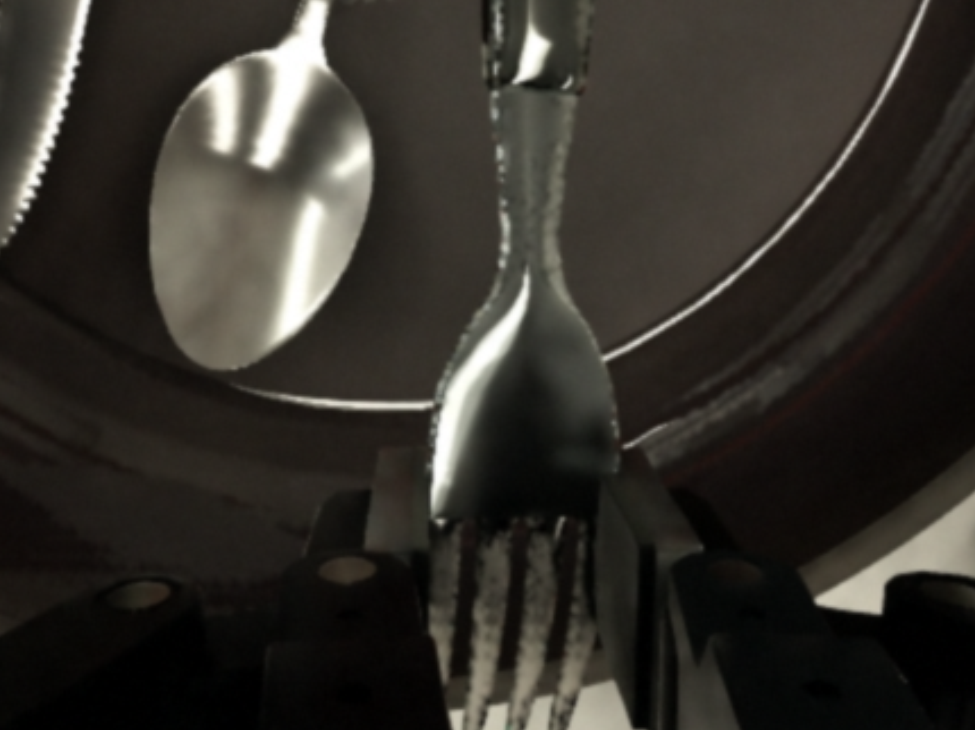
the spoon at 218,209 left or right of hand ... Left
delta to the knife at 41,41 (gripper frame) ... 8.6 centimetres left; 6.5 centimetres up; 7.9 centimetres forward
remaining stroke from fingertips to the spoon at 218,209 ... 8.0 centimetres
Wrist camera up/down from the tool axis toward the spoon at 218,209 ... Up
